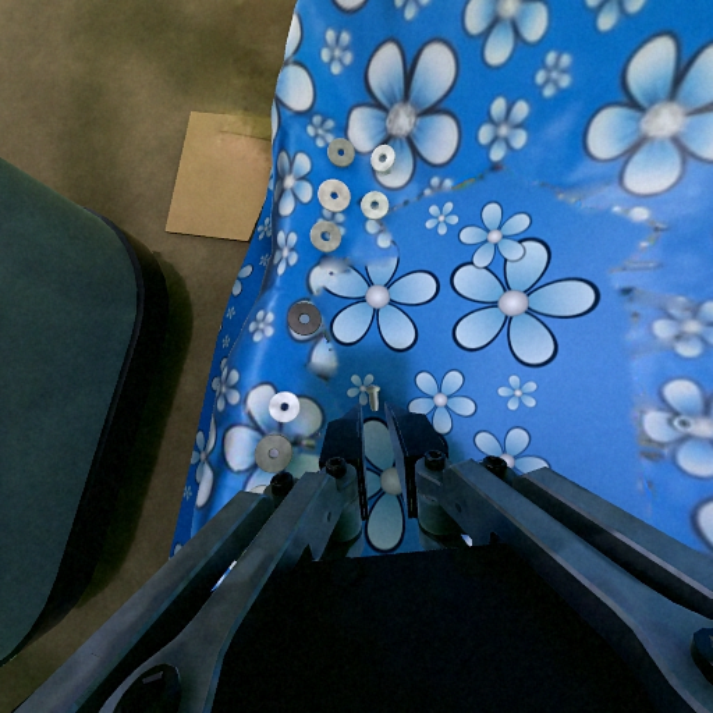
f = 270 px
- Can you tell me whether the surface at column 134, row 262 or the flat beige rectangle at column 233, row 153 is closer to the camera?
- The surface at column 134, row 262
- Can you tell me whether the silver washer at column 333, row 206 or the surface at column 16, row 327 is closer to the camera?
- The silver washer at column 333, row 206
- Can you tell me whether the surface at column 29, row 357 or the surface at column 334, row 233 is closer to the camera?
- The surface at column 334, row 233
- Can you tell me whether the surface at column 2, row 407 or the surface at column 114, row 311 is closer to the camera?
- The surface at column 2, row 407
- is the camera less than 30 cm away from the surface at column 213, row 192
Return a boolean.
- False
